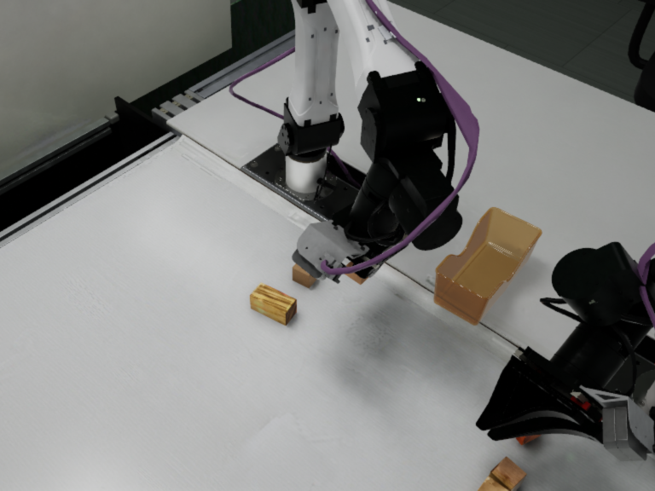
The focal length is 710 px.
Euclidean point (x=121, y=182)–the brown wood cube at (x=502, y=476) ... 740 mm
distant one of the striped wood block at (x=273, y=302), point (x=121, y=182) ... Point (x=121, y=182)
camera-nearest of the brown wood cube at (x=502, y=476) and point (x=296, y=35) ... The brown wood cube at (x=502, y=476)
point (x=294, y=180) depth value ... 1127 mm
